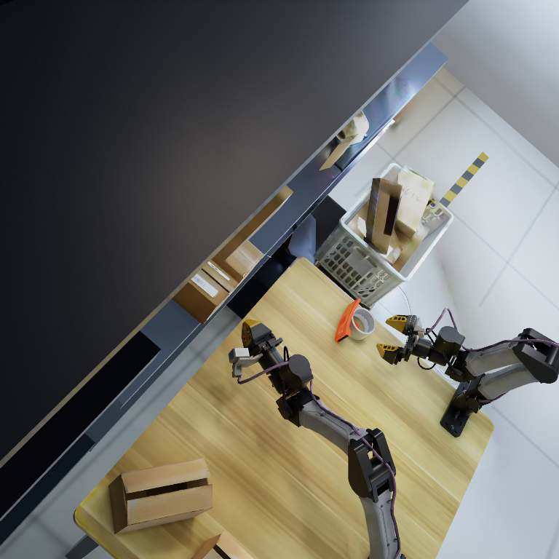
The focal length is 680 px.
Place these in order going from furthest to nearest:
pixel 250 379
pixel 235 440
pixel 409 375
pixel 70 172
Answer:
1. pixel 409 375
2. pixel 235 440
3. pixel 250 379
4. pixel 70 172

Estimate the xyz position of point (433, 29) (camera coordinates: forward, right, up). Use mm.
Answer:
(1221, 277, 450)

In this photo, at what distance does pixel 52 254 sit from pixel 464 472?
1.572 metres

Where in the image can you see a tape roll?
[353, 330]

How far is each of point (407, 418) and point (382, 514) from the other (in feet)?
1.568

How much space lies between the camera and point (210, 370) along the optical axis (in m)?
1.778

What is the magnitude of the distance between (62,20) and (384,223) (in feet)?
5.684

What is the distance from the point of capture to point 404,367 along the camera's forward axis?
2043mm

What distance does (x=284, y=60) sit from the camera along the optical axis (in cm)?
101.6

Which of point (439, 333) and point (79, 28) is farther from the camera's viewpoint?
point (439, 333)

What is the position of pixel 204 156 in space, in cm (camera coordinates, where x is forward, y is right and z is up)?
(86.6, -9.6, 15.7)

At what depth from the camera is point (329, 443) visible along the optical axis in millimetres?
1820

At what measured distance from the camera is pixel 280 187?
91.3cm

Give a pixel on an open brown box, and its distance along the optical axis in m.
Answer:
(156, 497), 1.420 m

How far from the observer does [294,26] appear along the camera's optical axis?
3.488ft

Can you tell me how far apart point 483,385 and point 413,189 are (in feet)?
3.146

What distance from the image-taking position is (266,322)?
191.7 centimetres

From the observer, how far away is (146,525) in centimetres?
149.7

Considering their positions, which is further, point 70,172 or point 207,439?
point 207,439
